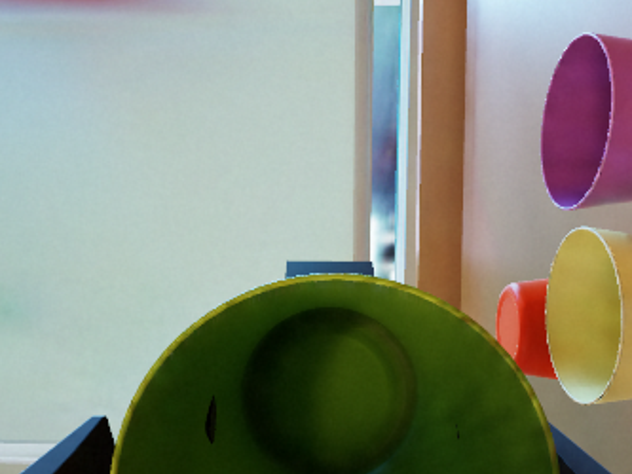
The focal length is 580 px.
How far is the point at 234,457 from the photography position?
0.159 m

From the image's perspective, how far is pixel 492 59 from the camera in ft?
2.379

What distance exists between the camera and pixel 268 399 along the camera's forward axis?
0.181 m

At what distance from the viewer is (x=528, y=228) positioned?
1.885 ft

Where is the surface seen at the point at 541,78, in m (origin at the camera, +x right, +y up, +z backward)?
(0.210, 0.145, -0.553)

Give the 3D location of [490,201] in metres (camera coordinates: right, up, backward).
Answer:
(0.213, 0.040, -0.714)

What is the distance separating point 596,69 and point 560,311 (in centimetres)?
12.0

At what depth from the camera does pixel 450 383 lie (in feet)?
0.477

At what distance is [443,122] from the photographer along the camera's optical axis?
865mm

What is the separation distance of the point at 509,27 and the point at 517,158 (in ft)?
0.502

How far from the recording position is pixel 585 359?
0.921ft

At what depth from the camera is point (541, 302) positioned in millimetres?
330

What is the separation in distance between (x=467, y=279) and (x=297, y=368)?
0.675 m

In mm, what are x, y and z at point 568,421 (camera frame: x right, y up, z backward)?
(206, -152, -462)

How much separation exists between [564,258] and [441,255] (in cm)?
57.9

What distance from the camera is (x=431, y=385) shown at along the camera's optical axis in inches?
6.42
